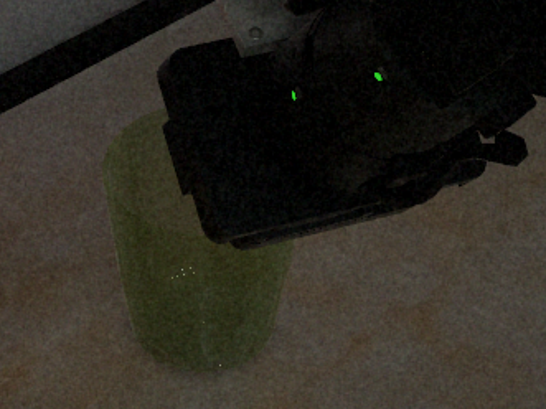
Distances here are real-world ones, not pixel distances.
Please compute the straight-line distance between pixel 451,126 and pixel 55,28. Reply in plain English. About 54 centimeters apart.
Pixel 170,38 vs pixel 451,126: is the first one nearer the camera? no
In terms of distance from the camera, does pixel 485,371 exceed pixel 55,28? no
What's the camera depth reading for pixel 315,371? Reply in plain English. 110 centimeters from the camera.
How far does pixel 170,38 sit from pixel 70,284? Reply in plain English. approx 18 centimeters
